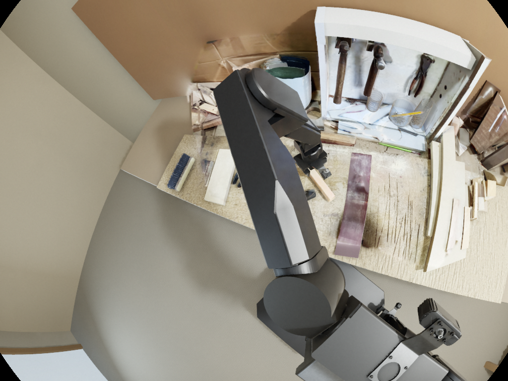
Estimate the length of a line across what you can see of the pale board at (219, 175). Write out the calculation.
True size: about 9.5 cm
Endpoints: (211, 173), (232, 179)
Size in pixels = sqrt((232 - 211)^2 + (179 - 173)^2) = 22 px
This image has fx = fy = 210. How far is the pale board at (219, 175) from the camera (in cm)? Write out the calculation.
Depth = focal length * true size / size in pixels = 210 * 9.5 / 22 = 90.7 cm
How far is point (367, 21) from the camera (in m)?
0.401
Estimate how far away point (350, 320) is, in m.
0.240
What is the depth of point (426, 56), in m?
0.447
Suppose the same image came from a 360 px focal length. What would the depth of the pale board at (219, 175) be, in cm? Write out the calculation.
Depth = focal length * true size / size in pixels = 360 * 9.5 / 22 = 155.5 cm
